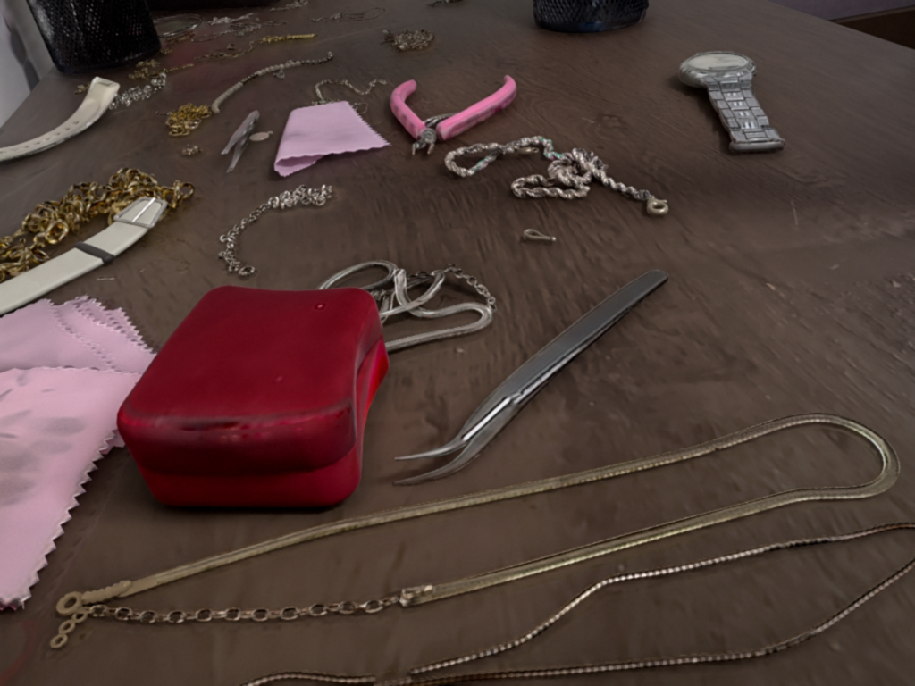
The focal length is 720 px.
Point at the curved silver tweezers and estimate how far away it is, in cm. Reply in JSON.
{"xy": [481, 422], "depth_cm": 18.1}
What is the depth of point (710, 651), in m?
0.136
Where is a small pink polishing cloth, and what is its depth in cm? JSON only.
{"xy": [308, 123], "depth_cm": 38.2}
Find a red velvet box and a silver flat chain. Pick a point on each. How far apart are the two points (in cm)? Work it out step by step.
Red velvet box: at (269, 402), depth ≈ 15.9 cm
Silver flat chain: at (482, 308), depth ≈ 23.2 cm
Gap across the image ≈ 5.5 cm
Depth gap = 23.2 - 15.9 = 7.3 cm
Straight-line distance = √(gap across the image² + depth gap²) = √(5.5² + 7.3²) = 9.1 cm
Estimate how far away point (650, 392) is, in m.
0.195
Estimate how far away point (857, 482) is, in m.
0.163
